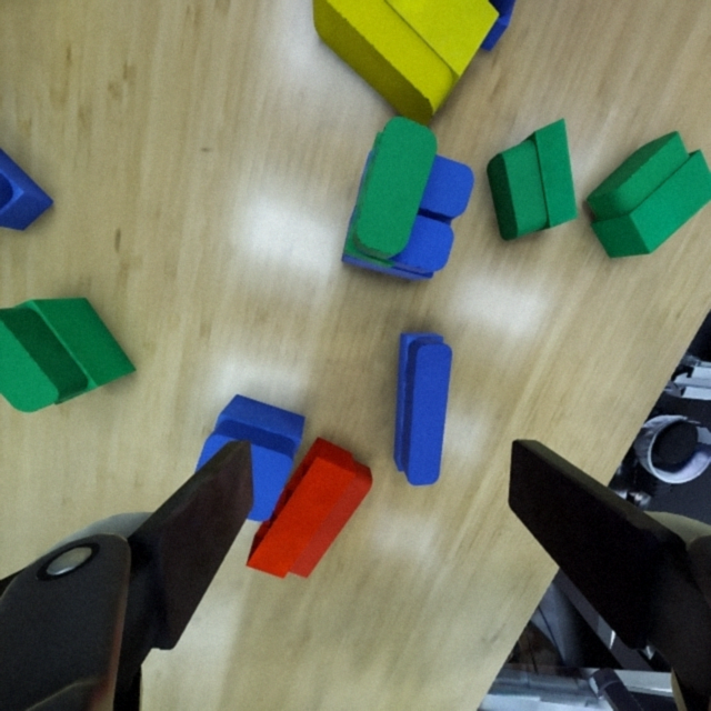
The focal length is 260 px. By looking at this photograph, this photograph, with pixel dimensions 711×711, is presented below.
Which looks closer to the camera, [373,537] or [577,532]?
[577,532]

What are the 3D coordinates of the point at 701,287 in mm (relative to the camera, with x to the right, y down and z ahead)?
(331, -65, 250)

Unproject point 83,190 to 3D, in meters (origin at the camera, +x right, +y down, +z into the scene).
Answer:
(-0.186, -0.113, 0.179)

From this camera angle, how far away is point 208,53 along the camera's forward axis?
168 mm

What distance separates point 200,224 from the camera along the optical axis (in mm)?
192

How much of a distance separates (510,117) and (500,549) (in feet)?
1.39

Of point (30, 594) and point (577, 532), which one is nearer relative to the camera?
point (30, 594)

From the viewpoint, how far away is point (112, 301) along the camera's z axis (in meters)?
0.20

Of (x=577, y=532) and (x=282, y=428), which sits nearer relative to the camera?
(x=577, y=532)

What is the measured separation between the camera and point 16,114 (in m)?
0.17

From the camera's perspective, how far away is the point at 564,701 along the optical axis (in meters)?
0.54

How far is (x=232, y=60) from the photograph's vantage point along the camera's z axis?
17.1 cm

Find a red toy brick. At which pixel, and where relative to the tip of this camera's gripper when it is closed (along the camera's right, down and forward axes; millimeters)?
(286, 544), offset (-69, 133, 142)

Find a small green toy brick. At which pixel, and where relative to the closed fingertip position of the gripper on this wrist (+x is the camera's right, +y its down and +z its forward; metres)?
[538, 206], offset (0.122, -0.142, 0.096)

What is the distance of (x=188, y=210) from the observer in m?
0.19

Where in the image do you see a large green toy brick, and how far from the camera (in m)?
(671, 181), 0.190 m

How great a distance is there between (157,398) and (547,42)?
15.77 inches

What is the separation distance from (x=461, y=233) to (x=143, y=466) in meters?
0.34

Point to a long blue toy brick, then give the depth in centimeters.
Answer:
[417,409], 20.4 centimeters

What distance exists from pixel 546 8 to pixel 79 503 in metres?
0.54

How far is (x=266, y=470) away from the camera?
0.18m
